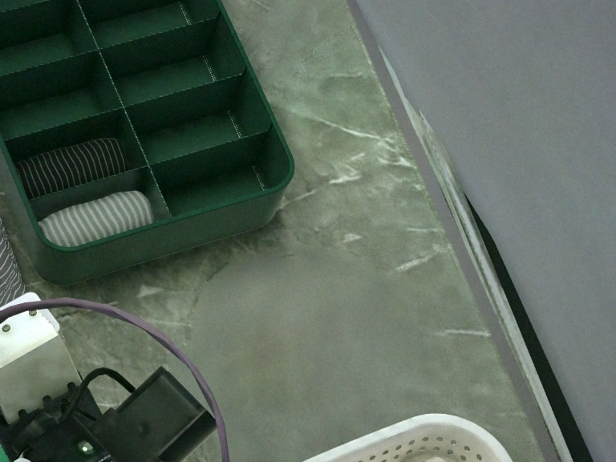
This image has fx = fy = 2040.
Determine the distance from the white plastic basket at x=437, y=425 to the point at x=378, y=247.
Answer:
Looks like 21 cm.
Length of the straight line joining the point at x=450, y=168 and the point at x=422, y=125?
Answer:
I get 5 cm.
What's the distance from my viewpoint to the white plastic basket at x=437, y=425?
Answer:
About 169 cm from the camera.
What's the z-distance of the point at x=422, y=125 from the camera?
Answer:
It's 193 cm away.
Need depth of the point at x=160, y=225 from the camera.
Answer:
It's 171 cm away.
depth of the point at x=277, y=28
Answer:
It's about 191 cm away.
Q: distance between the point at x=277, y=28 and the point at x=152, y=228?
Answer:
Roughly 30 cm in a straight line.
Could you check if the point at x=45, y=174 is closer to the camera than 400 cm? (yes/no)
Answer:
Yes.
